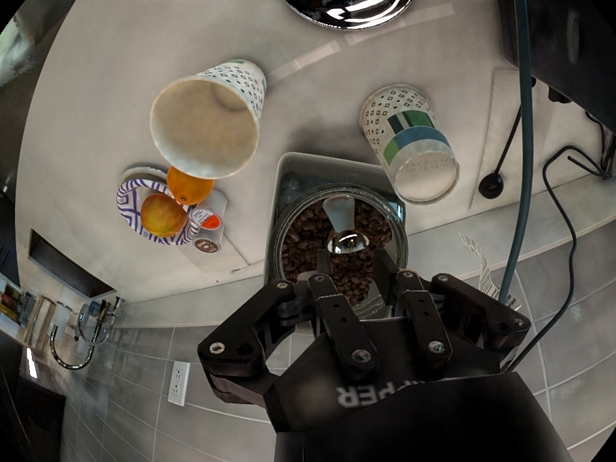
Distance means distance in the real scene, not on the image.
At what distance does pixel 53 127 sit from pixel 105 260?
0.440 m

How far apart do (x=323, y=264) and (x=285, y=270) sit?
164 mm

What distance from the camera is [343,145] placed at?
0.959 ft

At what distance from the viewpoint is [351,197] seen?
0.651ft

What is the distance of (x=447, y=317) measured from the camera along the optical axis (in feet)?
0.387

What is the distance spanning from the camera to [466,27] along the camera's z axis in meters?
0.160

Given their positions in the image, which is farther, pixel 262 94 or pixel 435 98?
pixel 435 98

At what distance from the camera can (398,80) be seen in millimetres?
222

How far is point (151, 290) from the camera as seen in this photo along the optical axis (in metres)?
0.678

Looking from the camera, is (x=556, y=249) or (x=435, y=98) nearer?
(x=435, y=98)

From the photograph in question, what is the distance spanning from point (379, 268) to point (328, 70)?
0.202 metres

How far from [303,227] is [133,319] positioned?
33.77 inches

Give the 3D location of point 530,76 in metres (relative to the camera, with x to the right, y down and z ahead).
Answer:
(0.137, -0.095, 0.090)

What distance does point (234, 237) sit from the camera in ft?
1.455

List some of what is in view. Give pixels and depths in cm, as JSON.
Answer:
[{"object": "fruit", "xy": [154, 218], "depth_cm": 31.9}, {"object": "coffee pod", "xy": [206, 210], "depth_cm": 32.4}, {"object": "silver spoon", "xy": [339, 218], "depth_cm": 23.0}]

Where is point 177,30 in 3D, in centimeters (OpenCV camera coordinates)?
(-13.5, -20.8, 17.8)

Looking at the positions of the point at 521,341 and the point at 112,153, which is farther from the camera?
the point at 112,153

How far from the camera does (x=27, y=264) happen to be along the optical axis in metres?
0.724
